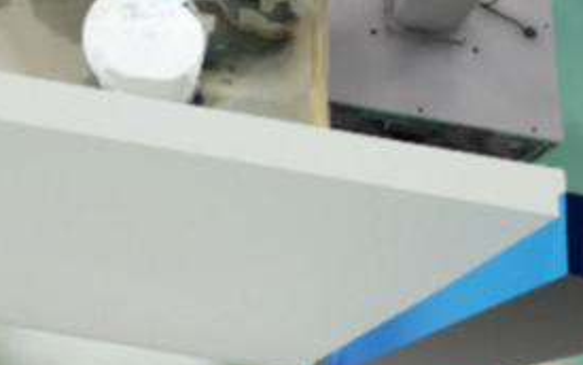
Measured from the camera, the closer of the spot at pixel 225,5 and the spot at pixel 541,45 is the spot at pixel 225,5.
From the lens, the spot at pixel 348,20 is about 1.5 m away.
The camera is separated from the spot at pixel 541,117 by 1.5 m.
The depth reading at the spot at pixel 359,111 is 1.5 m.
